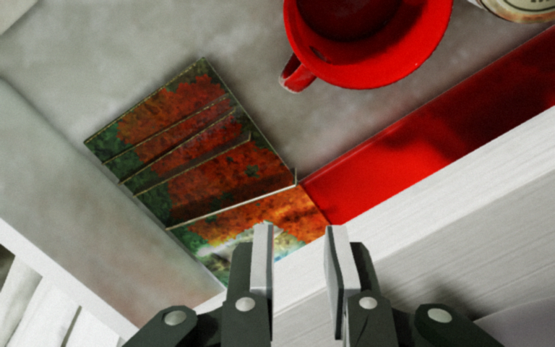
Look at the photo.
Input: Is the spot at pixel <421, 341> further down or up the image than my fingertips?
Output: down
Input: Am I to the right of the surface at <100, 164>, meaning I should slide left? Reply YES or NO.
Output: YES
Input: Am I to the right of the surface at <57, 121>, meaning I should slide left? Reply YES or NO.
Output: YES
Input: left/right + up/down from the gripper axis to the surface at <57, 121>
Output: 18.1 centimeters left, 3.0 centimeters down
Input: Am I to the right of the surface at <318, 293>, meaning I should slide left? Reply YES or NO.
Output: NO
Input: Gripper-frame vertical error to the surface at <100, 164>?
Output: 6.9 centimeters down
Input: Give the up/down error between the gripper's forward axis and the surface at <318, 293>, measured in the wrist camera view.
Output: 4.8 centimeters down
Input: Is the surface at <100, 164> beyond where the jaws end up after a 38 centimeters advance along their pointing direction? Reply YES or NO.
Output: NO
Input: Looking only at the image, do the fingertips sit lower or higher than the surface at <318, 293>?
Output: higher
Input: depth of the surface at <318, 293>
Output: 22.4 centimeters
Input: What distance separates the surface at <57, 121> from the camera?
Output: 37.7 centimeters
